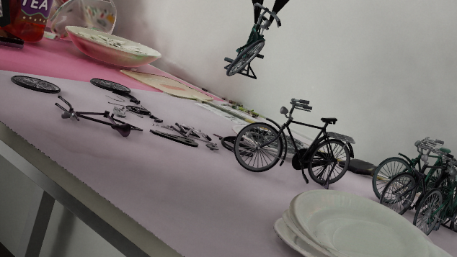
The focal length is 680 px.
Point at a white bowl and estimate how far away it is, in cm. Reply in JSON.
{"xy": [96, 51], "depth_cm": 137.9}
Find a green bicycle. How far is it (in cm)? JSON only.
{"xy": [418, 160], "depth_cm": 97.7}
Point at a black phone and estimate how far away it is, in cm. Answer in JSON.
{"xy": [6, 35], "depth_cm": 123.3}
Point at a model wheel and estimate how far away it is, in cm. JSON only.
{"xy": [27, 85], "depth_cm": 95.7}
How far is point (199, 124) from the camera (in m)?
1.093
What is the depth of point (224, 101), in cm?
142.3
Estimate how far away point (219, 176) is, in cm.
82.5
